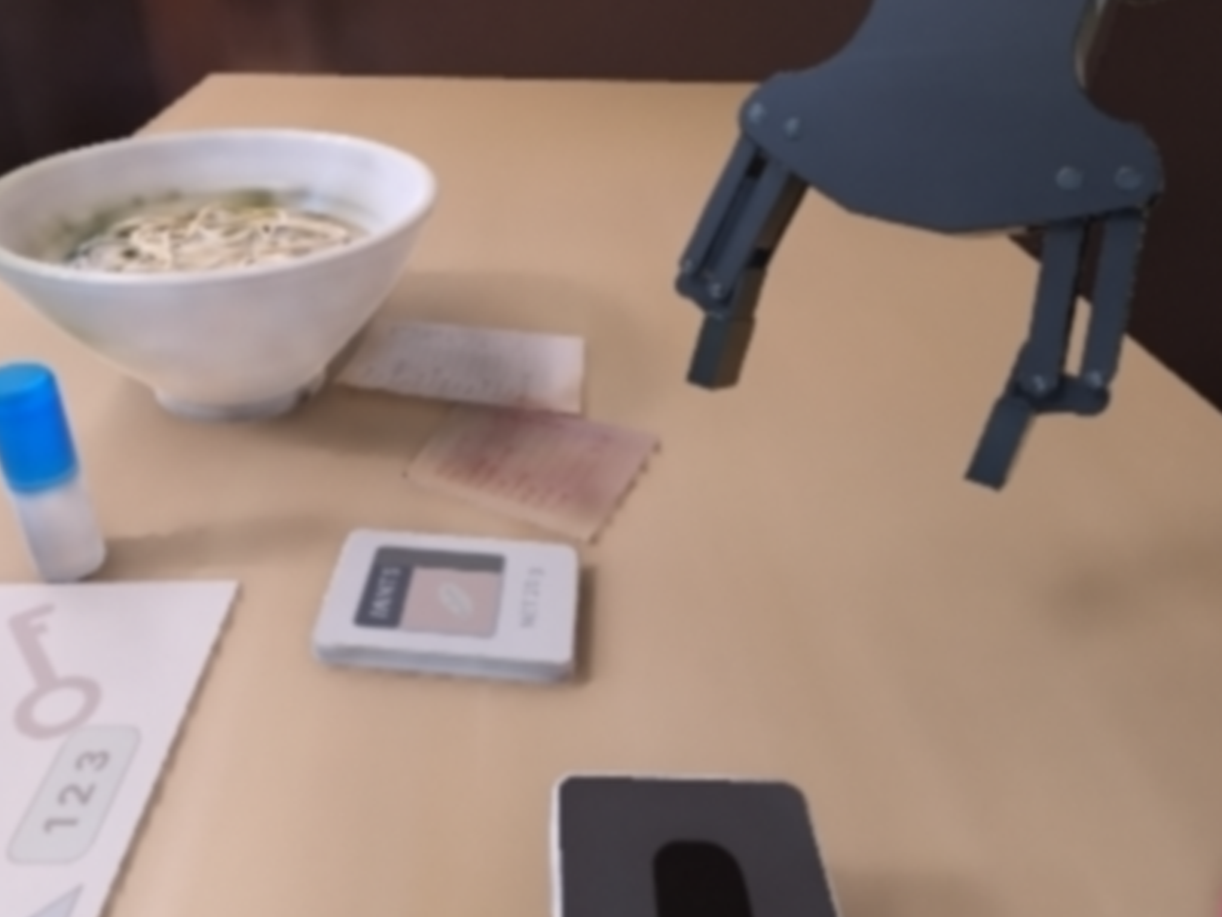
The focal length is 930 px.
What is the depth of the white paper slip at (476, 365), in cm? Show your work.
Actual span ~ 12.1 cm
Opposite edges: (357, 353), (582, 376)
Apparent span = sqrt((582 - 357)**2 + (376 - 353)**2) = 226 px
Distance from the camera = focal length * actual span / apparent span = 930 * 12.1 / 226 = 49.8 cm
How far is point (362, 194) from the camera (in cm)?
48.3
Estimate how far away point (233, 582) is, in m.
0.345
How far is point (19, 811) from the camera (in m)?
0.264
